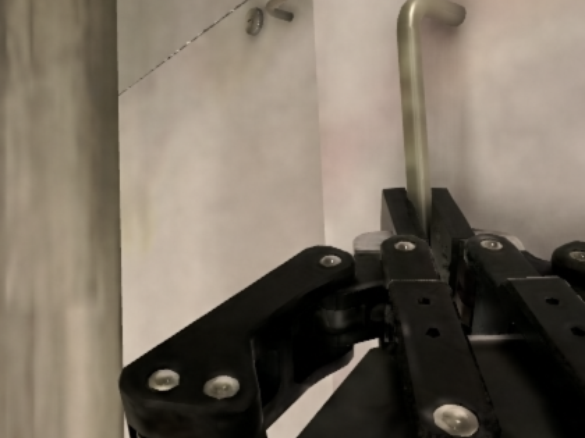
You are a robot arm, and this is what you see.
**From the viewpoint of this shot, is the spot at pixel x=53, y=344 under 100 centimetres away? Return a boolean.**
true

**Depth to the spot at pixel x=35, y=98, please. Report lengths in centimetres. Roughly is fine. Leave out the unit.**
79

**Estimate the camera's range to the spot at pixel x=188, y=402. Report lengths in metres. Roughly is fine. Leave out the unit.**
0.08

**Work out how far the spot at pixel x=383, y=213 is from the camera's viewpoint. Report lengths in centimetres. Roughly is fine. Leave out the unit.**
16

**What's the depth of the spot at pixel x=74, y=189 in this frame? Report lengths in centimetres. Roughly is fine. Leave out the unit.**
81

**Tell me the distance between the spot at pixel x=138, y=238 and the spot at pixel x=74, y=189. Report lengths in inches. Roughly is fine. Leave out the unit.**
8

